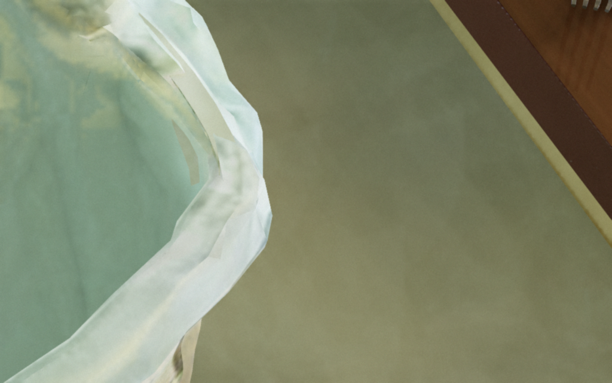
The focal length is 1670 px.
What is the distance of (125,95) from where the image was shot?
597mm

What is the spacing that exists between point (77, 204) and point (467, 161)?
0.252 m

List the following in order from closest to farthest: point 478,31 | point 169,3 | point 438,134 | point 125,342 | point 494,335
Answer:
1. point 125,342
2. point 169,3
3. point 478,31
4. point 494,335
5. point 438,134

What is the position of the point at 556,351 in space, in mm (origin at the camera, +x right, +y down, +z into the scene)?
(114, 73, 760)

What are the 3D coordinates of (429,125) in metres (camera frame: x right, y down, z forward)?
(0.061, -0.033, 0.828)

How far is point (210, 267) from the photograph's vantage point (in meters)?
0.534

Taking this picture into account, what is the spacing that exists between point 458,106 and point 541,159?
0.050 meters

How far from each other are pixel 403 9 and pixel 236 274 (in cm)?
35.0

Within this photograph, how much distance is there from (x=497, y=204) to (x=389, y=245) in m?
0.058

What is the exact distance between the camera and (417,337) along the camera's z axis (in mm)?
760

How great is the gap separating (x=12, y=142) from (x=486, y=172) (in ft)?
0.898

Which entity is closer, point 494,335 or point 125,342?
point 125,342

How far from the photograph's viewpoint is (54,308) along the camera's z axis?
2.121 feet

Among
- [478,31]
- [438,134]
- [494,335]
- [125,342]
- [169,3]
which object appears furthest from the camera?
[438,134]

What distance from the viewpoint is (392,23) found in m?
0.864

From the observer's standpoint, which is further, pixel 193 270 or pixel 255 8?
pixel 255 8

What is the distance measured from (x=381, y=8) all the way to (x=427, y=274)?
0.163 m

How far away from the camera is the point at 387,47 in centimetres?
85.5

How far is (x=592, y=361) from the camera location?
0.758 meters

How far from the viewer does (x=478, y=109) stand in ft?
2.741

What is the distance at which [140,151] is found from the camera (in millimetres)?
610

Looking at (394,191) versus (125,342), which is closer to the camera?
(125,342)

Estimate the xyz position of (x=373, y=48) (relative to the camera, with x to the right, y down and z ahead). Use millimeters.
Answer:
(35, -73, 854)
